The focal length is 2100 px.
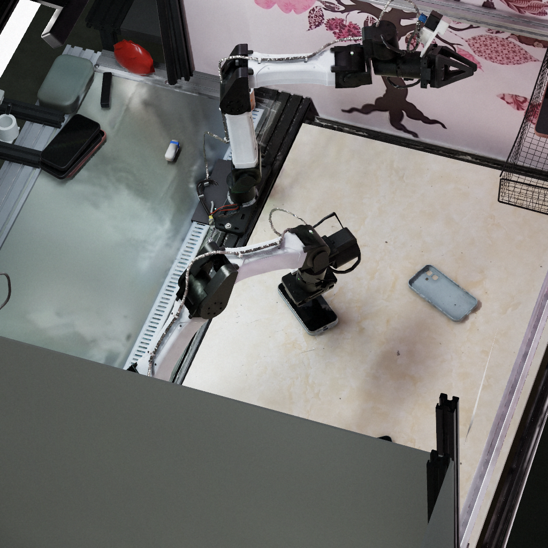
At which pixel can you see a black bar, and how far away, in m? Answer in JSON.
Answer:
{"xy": [103, 103], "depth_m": 4.872}

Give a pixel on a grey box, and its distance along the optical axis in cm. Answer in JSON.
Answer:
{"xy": [66, 78], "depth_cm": 488.9}

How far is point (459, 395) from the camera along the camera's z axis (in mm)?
4373

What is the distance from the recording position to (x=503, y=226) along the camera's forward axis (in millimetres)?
4614

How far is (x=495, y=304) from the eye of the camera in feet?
14.754

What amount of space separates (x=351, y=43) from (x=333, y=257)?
58.7 centimetres

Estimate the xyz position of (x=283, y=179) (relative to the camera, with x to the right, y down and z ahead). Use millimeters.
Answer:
(22, -214, 4733)

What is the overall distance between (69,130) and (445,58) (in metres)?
0.985

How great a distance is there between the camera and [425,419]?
4345 mm

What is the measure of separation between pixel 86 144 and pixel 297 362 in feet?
2.482

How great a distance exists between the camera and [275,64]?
14.161 feet

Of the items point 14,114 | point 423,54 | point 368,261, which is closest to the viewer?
point 423,54

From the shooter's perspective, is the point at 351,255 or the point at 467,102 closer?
the point at 351,255

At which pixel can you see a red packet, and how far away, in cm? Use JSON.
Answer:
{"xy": [141, 58], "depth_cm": 487.6}

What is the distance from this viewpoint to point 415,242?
460.6 cm

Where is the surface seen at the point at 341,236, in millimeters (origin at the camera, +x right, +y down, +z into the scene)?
(139, -77, 4314)

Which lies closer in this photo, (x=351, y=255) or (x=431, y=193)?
(x=351, y=255)

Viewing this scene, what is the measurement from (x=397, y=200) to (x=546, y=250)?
0.353 m

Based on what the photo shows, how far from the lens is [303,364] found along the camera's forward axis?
4444 millimetres

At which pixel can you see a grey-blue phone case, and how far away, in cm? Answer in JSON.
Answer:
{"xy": [458, 304], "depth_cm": 450.0}

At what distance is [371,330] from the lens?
4480 mm
